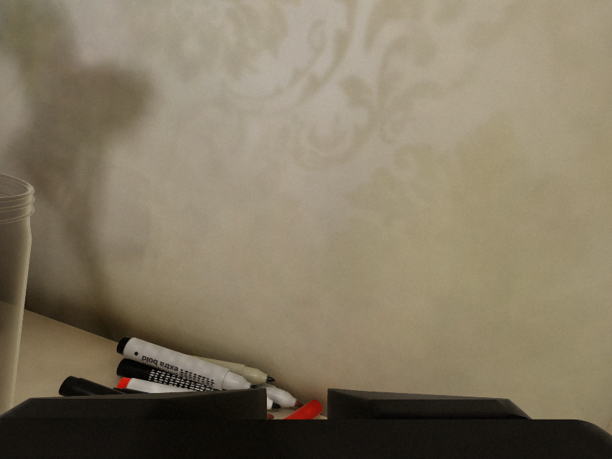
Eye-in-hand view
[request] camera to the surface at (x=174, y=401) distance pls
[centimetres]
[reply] 4.9 centimetres
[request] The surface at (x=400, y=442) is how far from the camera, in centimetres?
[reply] 3.7 centimetres
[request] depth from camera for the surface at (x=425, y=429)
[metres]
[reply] 0.039 metres
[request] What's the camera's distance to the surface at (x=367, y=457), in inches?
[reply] 1.4 inches
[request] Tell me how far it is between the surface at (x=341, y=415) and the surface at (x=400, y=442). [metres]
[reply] 0.037 metres
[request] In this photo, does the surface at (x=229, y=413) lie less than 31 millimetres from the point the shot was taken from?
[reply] no
